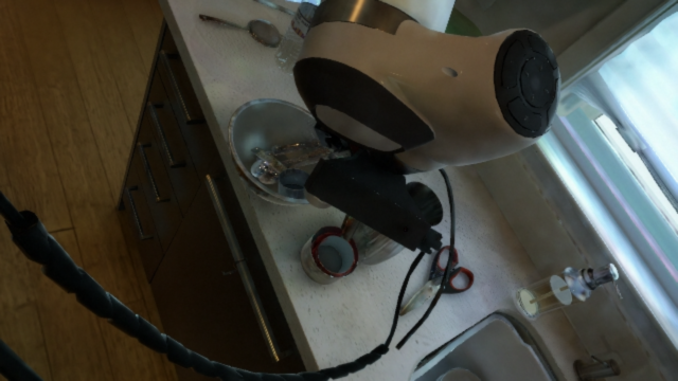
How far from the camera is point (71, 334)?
3.948ft

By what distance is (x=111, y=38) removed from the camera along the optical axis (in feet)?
5.913

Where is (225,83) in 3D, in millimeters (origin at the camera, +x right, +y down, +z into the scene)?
(-207, -196, 750)

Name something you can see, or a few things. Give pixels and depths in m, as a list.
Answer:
- scissors (427, 291): 0.732 m
- drawer (165, 120): 0.941 m
- metal measuring spoons (271, 176): 0.661 m
- clear soap dispenser (553, 289): 0.792 m

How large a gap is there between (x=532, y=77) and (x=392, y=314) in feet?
1.657

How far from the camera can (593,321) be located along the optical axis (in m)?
0.878

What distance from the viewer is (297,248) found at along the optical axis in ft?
2.136

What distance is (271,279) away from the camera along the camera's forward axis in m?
0.635

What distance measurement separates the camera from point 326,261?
0.645 metres

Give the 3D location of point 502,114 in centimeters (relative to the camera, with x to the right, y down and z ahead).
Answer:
(10.0, -4.6, 25.2)

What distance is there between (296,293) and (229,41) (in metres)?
0.512

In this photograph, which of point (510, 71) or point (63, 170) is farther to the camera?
point (63, 170)

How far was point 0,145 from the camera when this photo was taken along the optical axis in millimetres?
1361

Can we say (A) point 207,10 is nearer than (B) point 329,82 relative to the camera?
No

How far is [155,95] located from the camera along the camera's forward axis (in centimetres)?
97.0

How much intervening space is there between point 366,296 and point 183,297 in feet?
1.890

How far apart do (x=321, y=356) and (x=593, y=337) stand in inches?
25.61

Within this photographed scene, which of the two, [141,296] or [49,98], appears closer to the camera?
[141,296]
